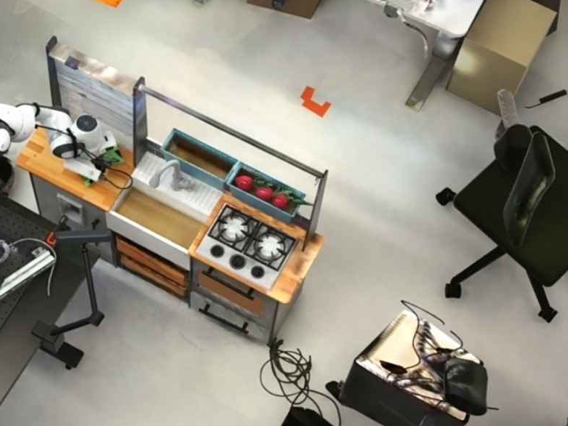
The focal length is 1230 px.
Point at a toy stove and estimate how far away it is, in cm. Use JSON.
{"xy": [265, 254], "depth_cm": 430.0}
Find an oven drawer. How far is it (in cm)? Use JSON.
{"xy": [208, 309], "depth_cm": 471.5}
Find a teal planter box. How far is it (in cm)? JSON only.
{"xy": [203, 169], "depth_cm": 434.4}
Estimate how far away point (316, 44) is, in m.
5.372
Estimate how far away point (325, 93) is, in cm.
526.6
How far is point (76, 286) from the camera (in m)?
4.101
